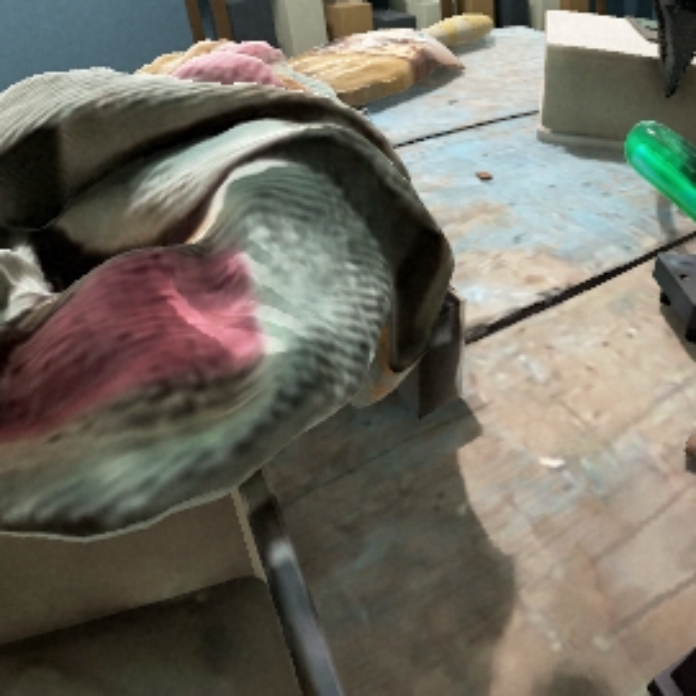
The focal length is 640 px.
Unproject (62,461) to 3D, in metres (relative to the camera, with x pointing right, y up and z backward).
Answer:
(-0.040, -0.015, -0.083)

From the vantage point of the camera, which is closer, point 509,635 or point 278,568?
point 278,568

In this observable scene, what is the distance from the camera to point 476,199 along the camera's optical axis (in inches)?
11.74

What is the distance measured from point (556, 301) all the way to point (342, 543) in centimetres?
13.4

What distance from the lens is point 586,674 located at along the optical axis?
0.127 m

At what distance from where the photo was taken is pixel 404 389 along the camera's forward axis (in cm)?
19.4

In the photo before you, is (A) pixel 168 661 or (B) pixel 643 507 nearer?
(A) pixel 168 661

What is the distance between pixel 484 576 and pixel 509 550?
1.0cm

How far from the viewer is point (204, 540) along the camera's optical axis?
0.133 m

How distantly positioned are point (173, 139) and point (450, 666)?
135 millimetres

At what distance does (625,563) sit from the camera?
149mm

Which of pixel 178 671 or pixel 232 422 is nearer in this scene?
pixel 232 422

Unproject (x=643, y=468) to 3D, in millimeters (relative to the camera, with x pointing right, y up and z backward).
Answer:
(87, -31, -172)

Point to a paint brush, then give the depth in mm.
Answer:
(350, 70), 397 mm

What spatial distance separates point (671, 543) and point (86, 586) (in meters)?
0.149

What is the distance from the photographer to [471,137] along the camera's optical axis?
0.360 metres

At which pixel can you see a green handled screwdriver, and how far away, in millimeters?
[681, 181], 215 millimeters

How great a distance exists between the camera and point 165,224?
5.39 inches

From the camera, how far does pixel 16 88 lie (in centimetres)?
14.2
